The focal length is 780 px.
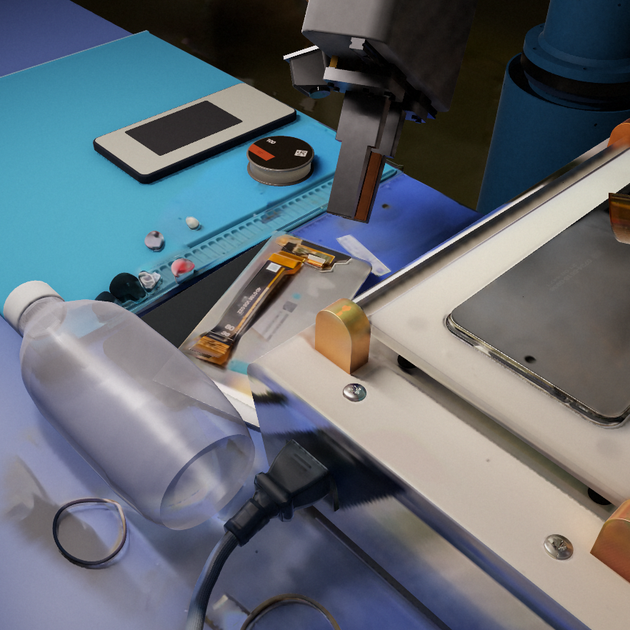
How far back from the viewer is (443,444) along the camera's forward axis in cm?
28.3

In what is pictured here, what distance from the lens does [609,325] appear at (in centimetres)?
29.7

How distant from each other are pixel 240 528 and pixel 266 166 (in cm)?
32.1

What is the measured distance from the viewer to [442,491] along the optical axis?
0.268 m

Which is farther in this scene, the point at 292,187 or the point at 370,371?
the point at 292,187

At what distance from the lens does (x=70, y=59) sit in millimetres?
721

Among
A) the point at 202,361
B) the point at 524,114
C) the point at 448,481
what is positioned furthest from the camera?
the point at 524,114

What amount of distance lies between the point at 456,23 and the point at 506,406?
269 millimetres

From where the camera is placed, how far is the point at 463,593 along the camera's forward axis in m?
0.286

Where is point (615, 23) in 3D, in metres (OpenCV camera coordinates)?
(0.287, -0.278, 0.759)

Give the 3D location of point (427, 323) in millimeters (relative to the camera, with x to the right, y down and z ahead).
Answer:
(43, 3, 301)

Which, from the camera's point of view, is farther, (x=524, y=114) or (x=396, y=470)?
(x=524, y=114)

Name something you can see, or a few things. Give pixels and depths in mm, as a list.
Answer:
- dark grey panel (561, 396): 272 mm
- clear plastic bottle (131, 368): 353 mm
- spool (274, 163): 566 mm
- brown ribbon cable (621, 211): 293 mm
- power cord (276, 499): 309 mm
- phone (156, 161): 577 mm

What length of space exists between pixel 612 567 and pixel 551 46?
67.7 centimetres

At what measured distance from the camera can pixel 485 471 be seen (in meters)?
0.275

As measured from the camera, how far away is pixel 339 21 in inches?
14.72

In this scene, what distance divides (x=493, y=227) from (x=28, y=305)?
24.0 cm

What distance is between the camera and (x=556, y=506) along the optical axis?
0.867 ft
